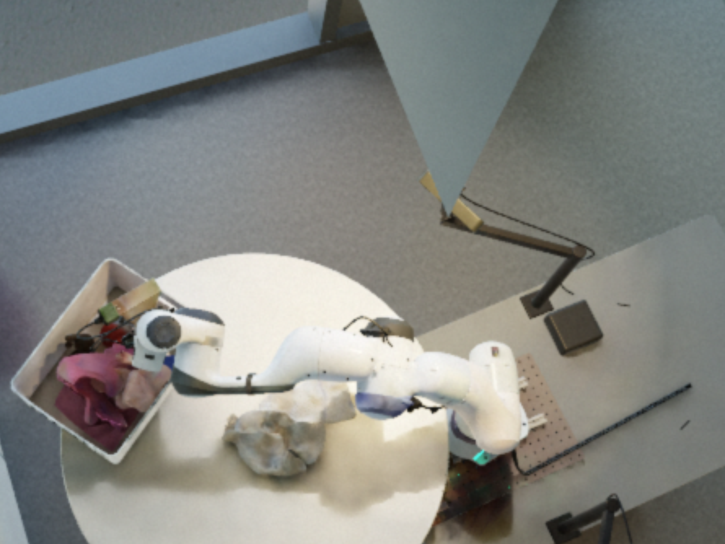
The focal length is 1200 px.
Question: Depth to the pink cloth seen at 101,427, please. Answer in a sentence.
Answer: The range from the camera to the pink cloth seen at 101,427 is 8.9 feet.

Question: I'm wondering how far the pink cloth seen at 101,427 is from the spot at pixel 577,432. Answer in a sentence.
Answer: Measured point to point, the spot at pixel 577,432 and the pink cloth seen at 101,427 are 4.0 feet apart.

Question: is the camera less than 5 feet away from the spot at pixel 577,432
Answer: nope

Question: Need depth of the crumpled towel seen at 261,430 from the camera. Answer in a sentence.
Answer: The camera sees the crumpled towel seen at 261,430 at a depth of 9.0 feet.

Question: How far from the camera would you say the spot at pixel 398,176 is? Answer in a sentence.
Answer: The spot at pixel 398,176 appears at a camera distance of 14.0 feet.

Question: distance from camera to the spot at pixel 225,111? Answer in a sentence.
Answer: The distance from the camera to the spot at pixel 225,111 is 14.0 feet.

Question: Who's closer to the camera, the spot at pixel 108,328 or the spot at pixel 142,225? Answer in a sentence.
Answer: Comparing how far the spot at pixel 108,328 and the spot at pixel 142,225 are from the camera, the nearer is the spot at pixel 108,328.

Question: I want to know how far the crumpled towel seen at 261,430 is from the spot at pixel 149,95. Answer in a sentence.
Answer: Between the crumpled towel seen at 261,430 and the spot at pixel 149,95, the distance is 6.0 feet.

